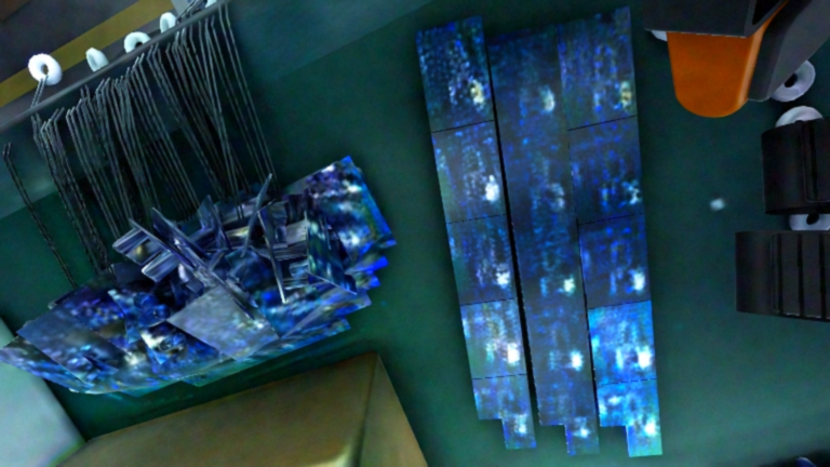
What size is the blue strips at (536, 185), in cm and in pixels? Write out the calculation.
Real size: about 18.4 cm
Endpoints: (521, 30), (561, 424)
Size in pixels = sqrt((561 - 521)^2 + (424 - 30)^2) = 396 px
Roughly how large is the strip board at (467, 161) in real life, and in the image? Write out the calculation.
Real size: about 4.0 cm
Endpoints: (462, 126), (477, 218)
Size in pixels = sqrt((477 - 462)^2 + (218 - 126)^2) = 93 px
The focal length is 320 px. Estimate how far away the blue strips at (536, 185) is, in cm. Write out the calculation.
Distance from the camera = focal length * real size / size in pixels = 320 * 18.4 / 396 = 14.9 cm
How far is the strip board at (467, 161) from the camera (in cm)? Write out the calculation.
Distance from the camera = focal length * real size / size in pixels = 320 * 4.0 / 93 = 13.8 cm
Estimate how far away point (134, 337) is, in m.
0.156
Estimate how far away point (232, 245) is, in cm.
13.2
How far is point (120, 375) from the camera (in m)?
0.169
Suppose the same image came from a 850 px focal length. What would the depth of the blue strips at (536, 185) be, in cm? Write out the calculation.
Distance from the camera = focal length * real size / size in pixels = 850 * 18.4 / 396 = 39.5 cm
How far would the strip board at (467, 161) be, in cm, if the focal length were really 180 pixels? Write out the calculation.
Distance from the camera = focal length * real size / size in pixels = 180 * 4.0 / 93 = 7.7 cm
